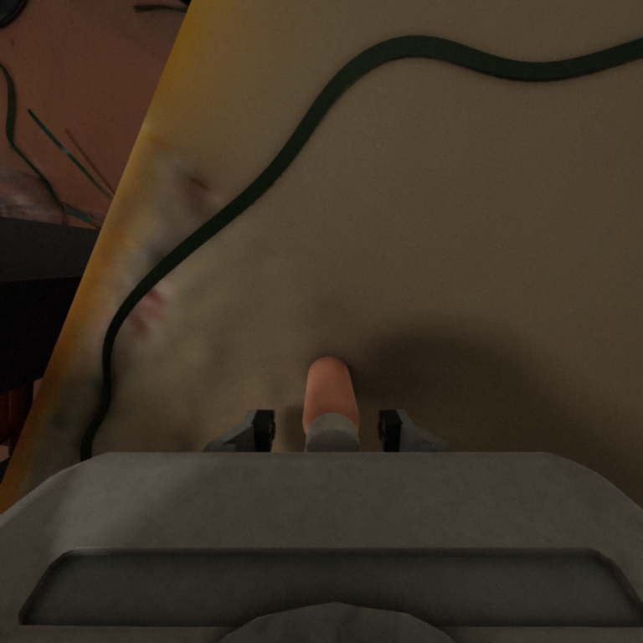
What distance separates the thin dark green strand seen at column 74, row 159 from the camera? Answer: Maybe 764 mm.
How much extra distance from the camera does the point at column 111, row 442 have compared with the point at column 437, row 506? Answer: Estimated 153 mm.
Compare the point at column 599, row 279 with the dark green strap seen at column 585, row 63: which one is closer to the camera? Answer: The dark green strap seen at column 585, row 63 is closer.
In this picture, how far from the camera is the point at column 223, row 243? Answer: Estimated at 196 mm.
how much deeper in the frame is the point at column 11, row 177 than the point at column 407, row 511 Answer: Approximately 672 mm.
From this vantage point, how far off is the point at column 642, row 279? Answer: 201 mm.
